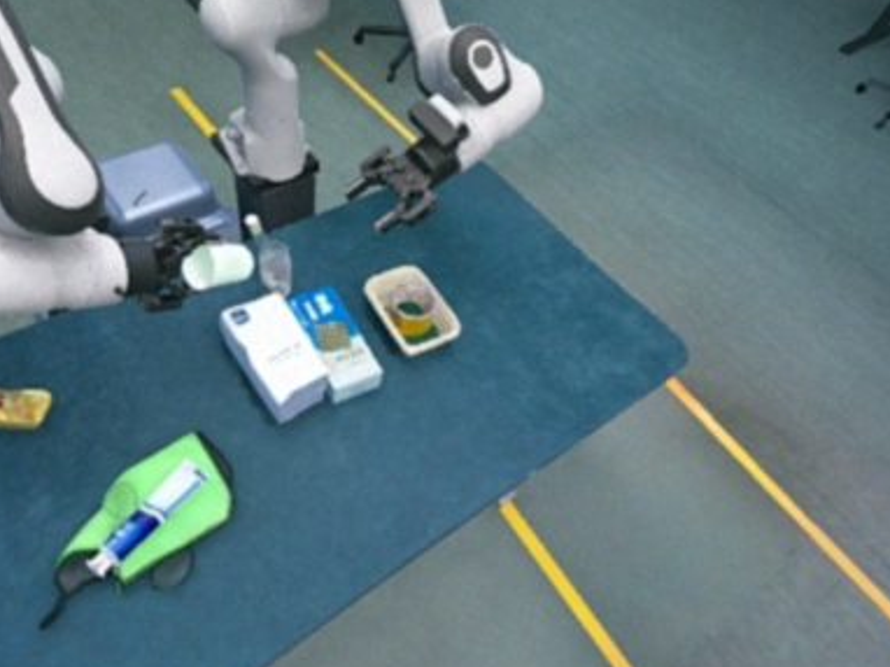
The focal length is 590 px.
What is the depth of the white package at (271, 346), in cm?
102.3
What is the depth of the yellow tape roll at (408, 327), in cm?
115.4
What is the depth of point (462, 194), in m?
1.393
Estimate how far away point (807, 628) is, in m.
1.676
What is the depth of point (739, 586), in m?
1.719
